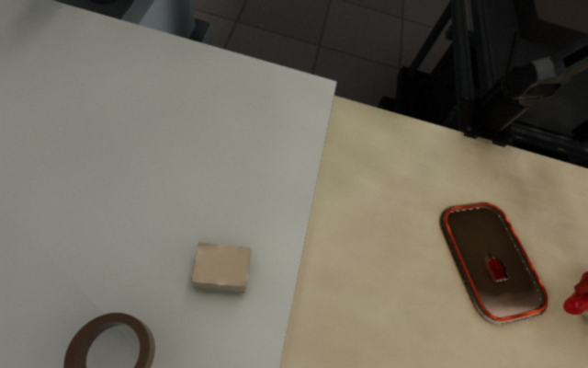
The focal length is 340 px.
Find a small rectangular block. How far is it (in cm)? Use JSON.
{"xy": [220, 272], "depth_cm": 49.3}
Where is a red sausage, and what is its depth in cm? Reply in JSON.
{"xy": [572, 306], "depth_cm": 51.8}
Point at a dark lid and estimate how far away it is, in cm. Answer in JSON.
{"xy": [486, 274], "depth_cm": 62.8}
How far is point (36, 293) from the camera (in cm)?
48.4
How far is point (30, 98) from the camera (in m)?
0.629
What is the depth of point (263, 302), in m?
0.533
